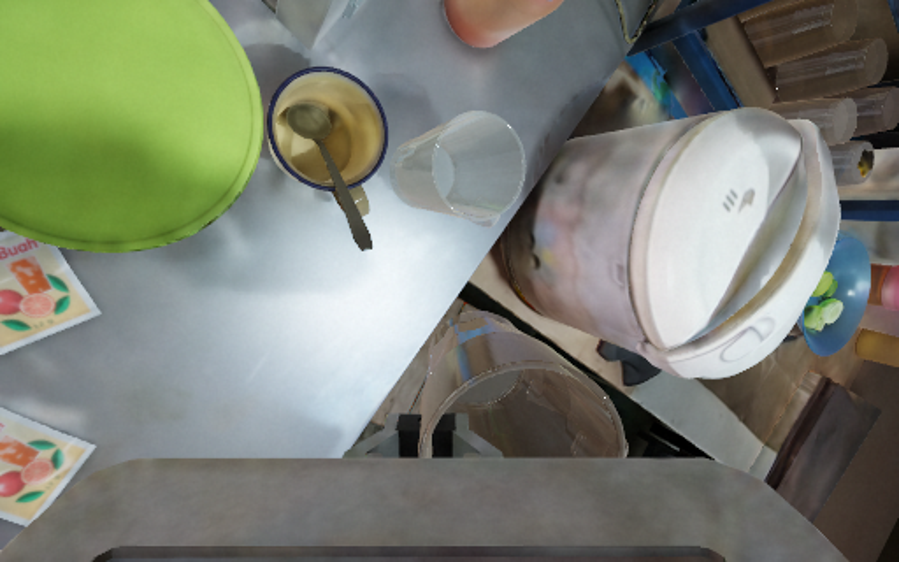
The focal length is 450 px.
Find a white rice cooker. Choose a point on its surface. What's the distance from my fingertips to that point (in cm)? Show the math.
Where the fingertips would meet: at (428, 427), depth ~ 19.5 cm
White rice cooker: at (727, 252), depth ~ 38.3 cm
Forward = object depth - fingertip depth = 38.3 - 19.5 = 18.8 cm
Right of the fingertips ~ 24.5 cm
Down from the fingertips ~ -8.8 cm
Distance = sqrt(forward**2 + right**2 + down**2) = sqrt(18.8**2 + 24.5**2 + (-8.8)**2) = 32.1 cm
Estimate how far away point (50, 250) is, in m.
0.320
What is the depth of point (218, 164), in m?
0.236
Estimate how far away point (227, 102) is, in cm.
23.3
